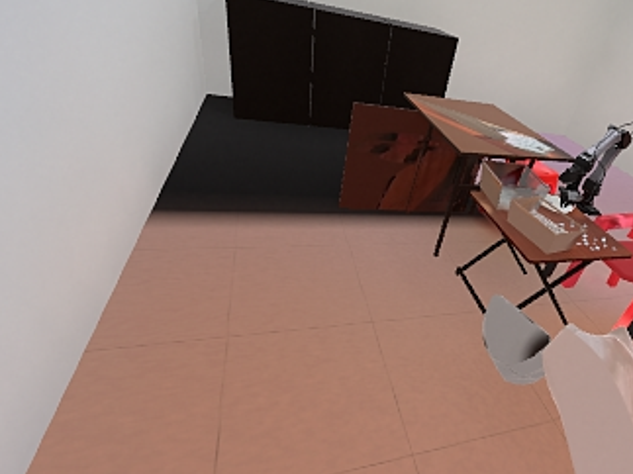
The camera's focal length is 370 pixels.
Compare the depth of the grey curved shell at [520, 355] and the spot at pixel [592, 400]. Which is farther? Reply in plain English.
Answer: The grey curved shell at [520, 355] is the more distant one.
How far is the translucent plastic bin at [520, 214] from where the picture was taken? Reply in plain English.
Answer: Close to 1.413 m.
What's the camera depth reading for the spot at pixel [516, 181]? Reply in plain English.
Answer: It's roughly 1.761 m from the lens.
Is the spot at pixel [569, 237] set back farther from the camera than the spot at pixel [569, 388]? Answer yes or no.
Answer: Yes.
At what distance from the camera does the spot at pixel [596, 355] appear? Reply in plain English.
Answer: Around 1.005 m.
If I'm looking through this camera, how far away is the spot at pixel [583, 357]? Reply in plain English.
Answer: That's 1.000 m.
